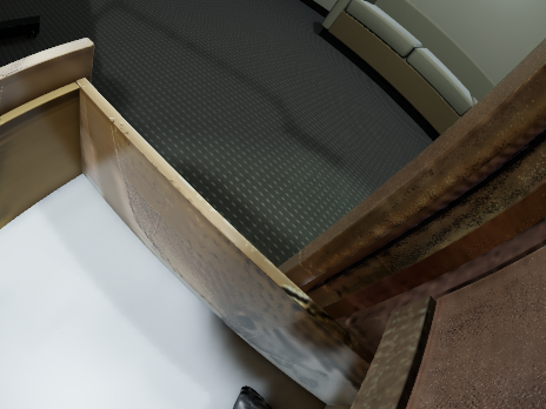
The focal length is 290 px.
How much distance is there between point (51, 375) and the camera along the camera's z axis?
20.4cm

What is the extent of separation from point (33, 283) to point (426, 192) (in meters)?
0.39

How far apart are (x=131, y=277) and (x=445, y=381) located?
0.32 m

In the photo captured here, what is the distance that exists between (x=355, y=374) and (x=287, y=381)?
0.12 metres

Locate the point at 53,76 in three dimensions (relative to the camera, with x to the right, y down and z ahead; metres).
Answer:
(-0.207, -0.123, 0.206)

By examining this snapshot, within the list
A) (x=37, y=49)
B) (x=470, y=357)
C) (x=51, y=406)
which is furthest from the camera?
(x=37, y=49)

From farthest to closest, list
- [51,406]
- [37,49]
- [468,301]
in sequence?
[37,49] > [51,406] > [468,301]

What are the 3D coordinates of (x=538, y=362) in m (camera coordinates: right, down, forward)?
(0.107, 0.062, 0.071)

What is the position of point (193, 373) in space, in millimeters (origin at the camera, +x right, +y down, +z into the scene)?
(-88, 186, 280)

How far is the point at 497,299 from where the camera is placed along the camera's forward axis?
0.12 metres

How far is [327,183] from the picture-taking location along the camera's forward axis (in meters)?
1.06

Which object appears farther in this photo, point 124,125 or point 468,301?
point 124,125

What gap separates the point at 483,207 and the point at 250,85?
3.841 ft

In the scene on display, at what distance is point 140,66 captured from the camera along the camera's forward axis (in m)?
0.95

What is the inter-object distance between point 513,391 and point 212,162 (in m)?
0.86

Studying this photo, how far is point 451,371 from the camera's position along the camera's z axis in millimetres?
111

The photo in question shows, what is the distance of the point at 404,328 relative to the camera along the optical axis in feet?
0.57

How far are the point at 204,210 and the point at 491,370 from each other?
0.22 meters

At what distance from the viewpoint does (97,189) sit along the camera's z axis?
33.7 centimetres

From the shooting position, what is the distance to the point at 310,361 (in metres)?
0.27

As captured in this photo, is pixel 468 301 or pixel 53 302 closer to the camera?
pixel 468 301

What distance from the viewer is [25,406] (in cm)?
17.0

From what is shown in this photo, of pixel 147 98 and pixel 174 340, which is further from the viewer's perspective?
pixel 147 98
